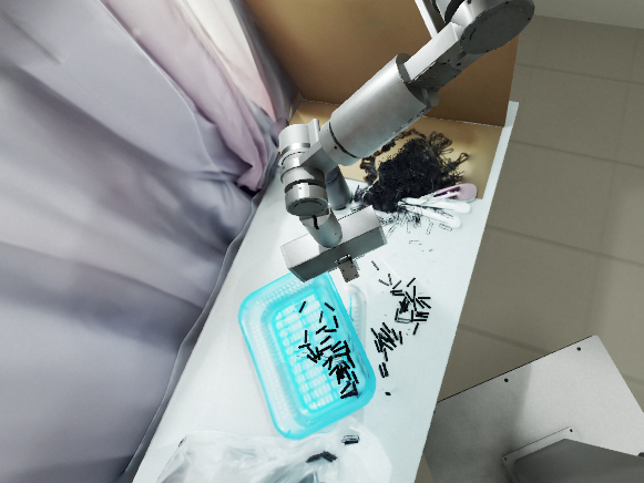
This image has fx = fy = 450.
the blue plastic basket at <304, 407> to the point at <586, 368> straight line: 0.710 meters
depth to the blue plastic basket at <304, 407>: 0.897 meters
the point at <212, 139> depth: 0.878 meters
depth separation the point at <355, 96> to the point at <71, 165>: 0.184 meters
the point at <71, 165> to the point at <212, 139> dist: 0.253 meters
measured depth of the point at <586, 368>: 1.062 meters
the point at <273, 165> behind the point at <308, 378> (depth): 0.210 meters
